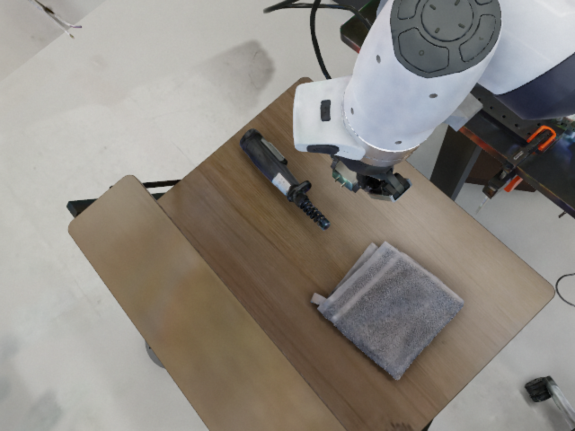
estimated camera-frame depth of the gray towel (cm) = 74.2
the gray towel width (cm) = 17.8
